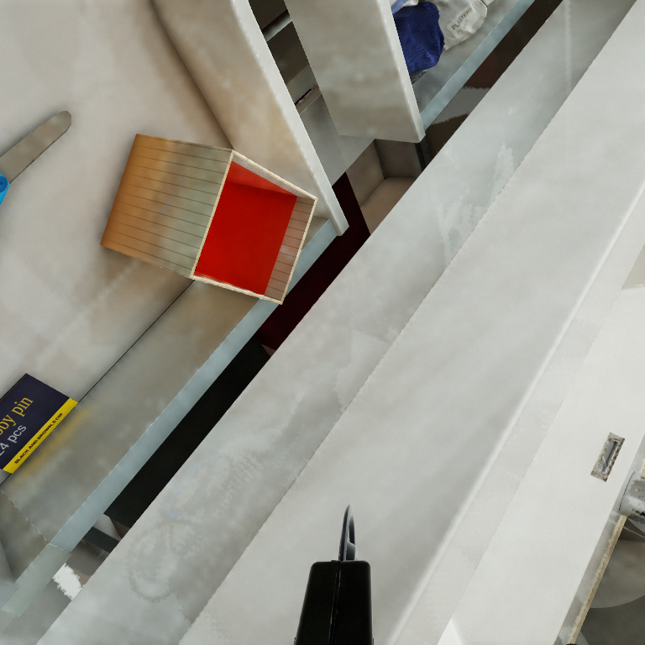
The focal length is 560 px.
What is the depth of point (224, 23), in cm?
29.5
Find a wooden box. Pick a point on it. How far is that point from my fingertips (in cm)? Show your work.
Where the fingertips would meet: pixel (341, 593), depth ~ 13.2 cm
Wooden box: pixel (191, 227), depth ~ 28.9 cm
Ahead = object depth - fingertip depth = 28.9 - 13.2 = 15.7 cm
Right of the fingertips ~ -8.5 cm
Down from the fingertips ~ -11.4 cm
Distance = sqrt(ahead**2 + right**2 + down**2) = sqrt(15.7**2 + (-8.5)**2 + (-11.4)**2) = 21.2 cm
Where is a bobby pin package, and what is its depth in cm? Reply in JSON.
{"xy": [23, 403], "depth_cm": 32.1}
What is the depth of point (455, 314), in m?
0.26
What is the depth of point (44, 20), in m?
0.28
